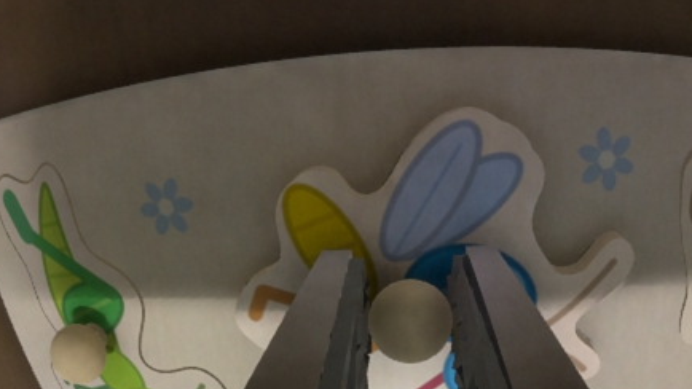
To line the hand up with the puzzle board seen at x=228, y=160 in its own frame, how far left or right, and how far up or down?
left 2.9 cm, then up 2.0 cm

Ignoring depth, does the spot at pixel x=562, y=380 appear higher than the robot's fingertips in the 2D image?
no

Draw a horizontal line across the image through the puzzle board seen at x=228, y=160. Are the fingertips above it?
no

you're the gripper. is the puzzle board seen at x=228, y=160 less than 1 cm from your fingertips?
no

